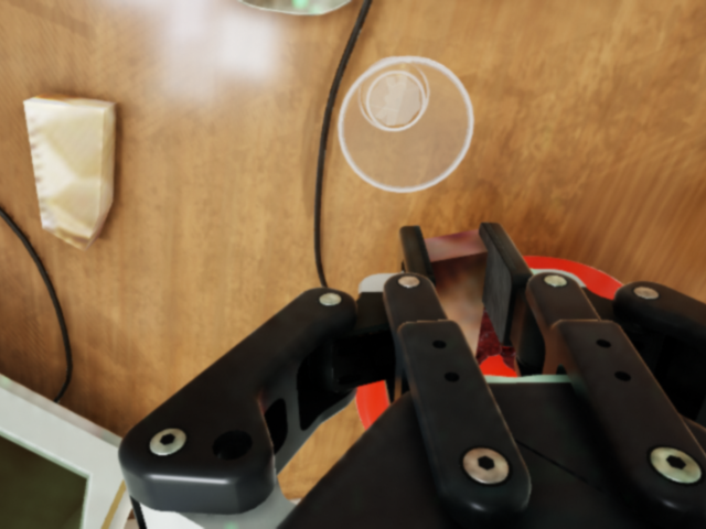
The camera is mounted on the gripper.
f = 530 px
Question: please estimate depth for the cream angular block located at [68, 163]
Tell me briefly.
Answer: The camera is 23.3 centimetres from the cream angular block located at [68, 163].

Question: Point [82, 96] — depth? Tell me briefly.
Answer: That's 23.6 centimetres.

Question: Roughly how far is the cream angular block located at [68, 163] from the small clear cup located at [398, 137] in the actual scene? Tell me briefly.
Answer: Somewhere around 14.6 centimetres.

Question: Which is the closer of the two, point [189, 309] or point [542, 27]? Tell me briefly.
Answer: Point [542, 27] is closer.

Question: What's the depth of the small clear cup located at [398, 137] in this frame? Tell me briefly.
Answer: That's 22.6 centimetres.

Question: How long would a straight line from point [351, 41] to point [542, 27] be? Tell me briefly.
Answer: The distance is about 8.3 centimetres.

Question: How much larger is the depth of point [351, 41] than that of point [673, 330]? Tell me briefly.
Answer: The gap is 10.4 centimetres.

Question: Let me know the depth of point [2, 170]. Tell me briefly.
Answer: Around 25.3 centimetres.

